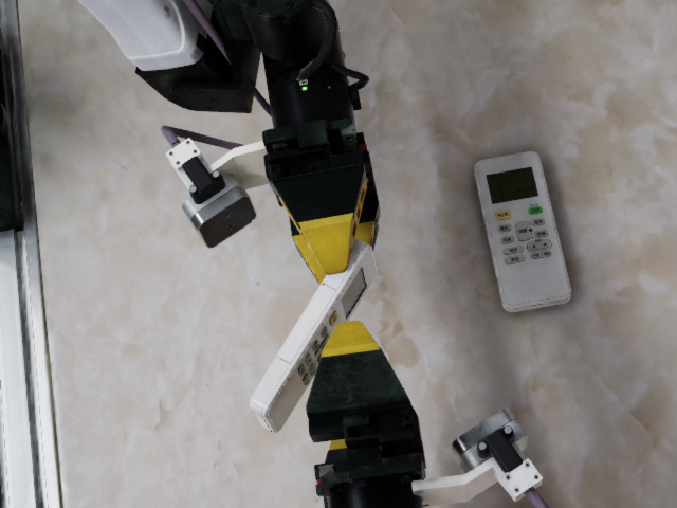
1. Could you estimate how far the white remote control at (332, 308) is from the camera in centimetres? Return JSON.
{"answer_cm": 80.2}
2. Check: the point at (294, 449) nearer than 56 cm to camera? Return JSON.
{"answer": false}
3. how far is the point at (460, 395) from the point at (394, 236) in real life
In centimetres, please. Return JSON.
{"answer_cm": 14.3}
4. Please tell me the depth of the point at (463, 35) as seen from the camera. In centimetres, please. Return JSON.
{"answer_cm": 109.9}
5. What distance separates the point at (410, 127) from the camera in centimetres? Return JSON.
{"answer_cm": 107.0}
6. What is the depth value of the point at (6, 400) in centimetres? Return JSON.
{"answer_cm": 101.6}
